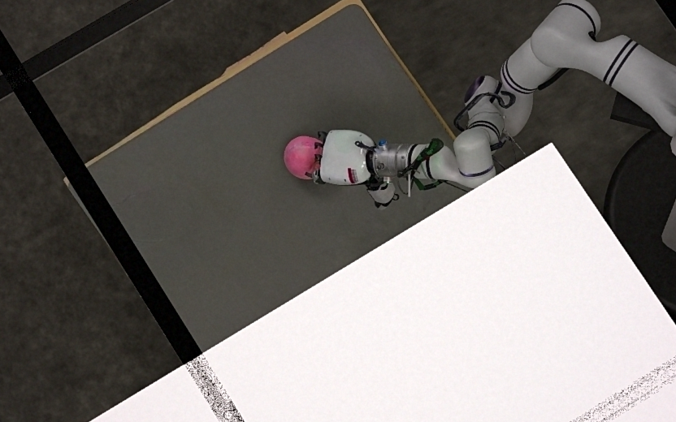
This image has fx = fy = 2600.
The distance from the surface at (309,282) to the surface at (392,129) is 1 foot.
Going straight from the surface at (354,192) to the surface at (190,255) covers 1 foot.
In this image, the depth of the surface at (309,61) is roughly 15 feet.
